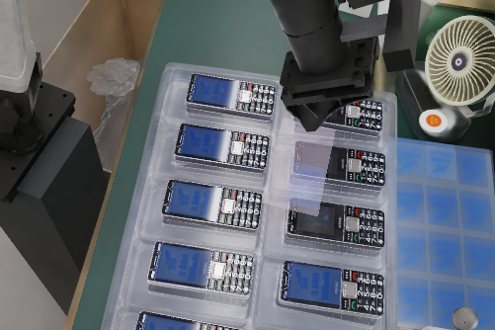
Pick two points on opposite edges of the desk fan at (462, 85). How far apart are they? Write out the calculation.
True span ≈ 14.2 cm
Edge pixels: (425, 41), (487, 113)
Span in pixels = sqrt((487 - 425)^2 + (113 - 41)^2) = 95 px
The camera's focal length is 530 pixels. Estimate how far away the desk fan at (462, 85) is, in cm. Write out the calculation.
Depth = focal length * true span / span in pixels = 530 * 14.2 / 95 = 79.2 cm
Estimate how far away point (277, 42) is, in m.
0.882
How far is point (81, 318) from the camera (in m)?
0.669
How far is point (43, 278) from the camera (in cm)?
114.5
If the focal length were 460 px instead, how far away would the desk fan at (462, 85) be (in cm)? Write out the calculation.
Depth = focal length * true span / span in pixels = 460 * 14.2 / 95 = 68.8 cm
